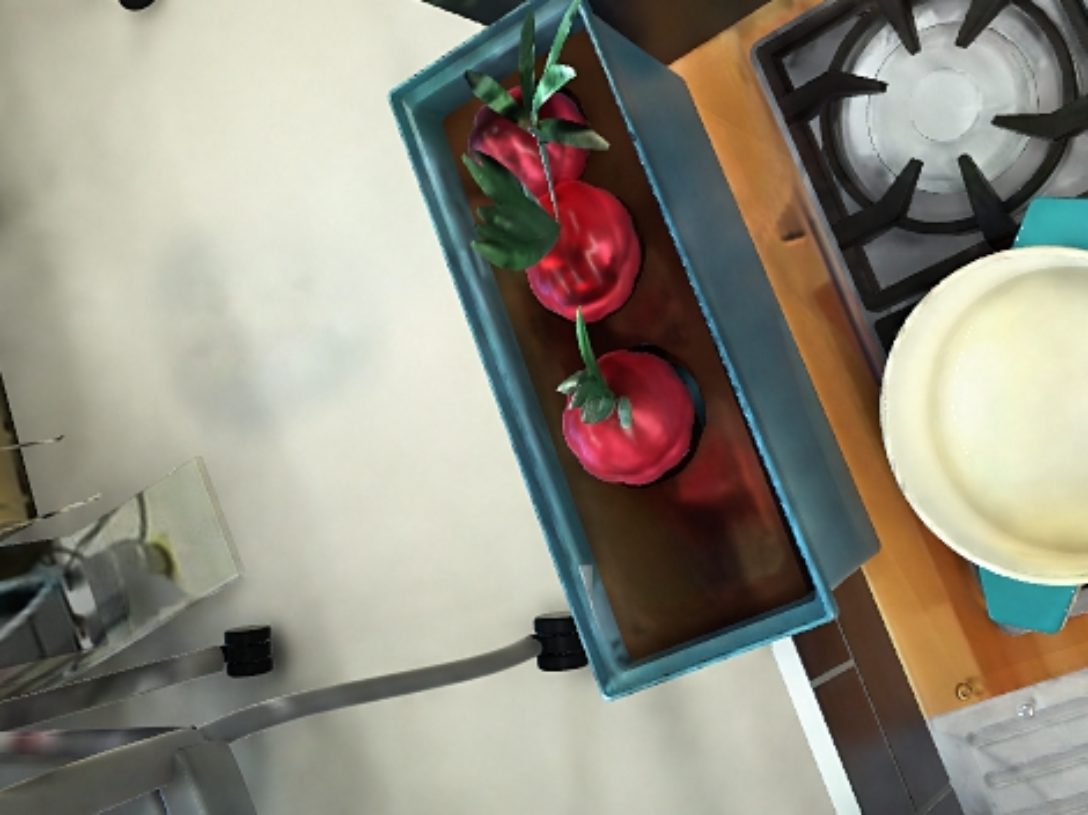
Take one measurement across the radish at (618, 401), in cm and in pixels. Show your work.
Real size ≈ 4.7 cm
Opposite edges: (581, 460), (648, 354)
Size in the image = sqrt((648 - 581)^2 + (460 - 354)^2) = 125 px
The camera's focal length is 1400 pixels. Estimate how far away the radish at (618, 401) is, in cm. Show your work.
Distance = focal length * real size / size in the image = 1400 * 4.7 / 125 = 52.6 cm
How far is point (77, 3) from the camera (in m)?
1.813
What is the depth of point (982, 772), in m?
0.613
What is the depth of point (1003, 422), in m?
0.574
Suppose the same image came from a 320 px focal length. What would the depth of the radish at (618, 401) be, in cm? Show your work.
Distance = focal length * real size / size in the image = 320 * 4.7 / 125 = 12.0 cm
